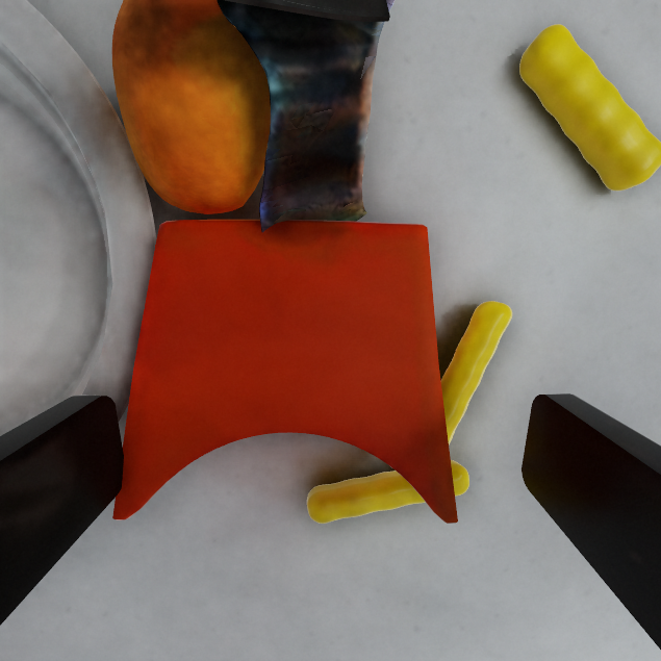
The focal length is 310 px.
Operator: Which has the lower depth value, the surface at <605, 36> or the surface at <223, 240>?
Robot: The surface at <223, 240>, I think.
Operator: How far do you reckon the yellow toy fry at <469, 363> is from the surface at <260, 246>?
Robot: About 66 mm, straight-line.
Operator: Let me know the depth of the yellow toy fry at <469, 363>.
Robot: 91 mm, roughly.
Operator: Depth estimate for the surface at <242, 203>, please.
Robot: Estimated at 77 mm.
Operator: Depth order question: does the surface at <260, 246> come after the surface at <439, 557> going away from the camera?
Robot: no
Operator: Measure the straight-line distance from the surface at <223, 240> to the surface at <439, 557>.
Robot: Straight line: 125 mm.
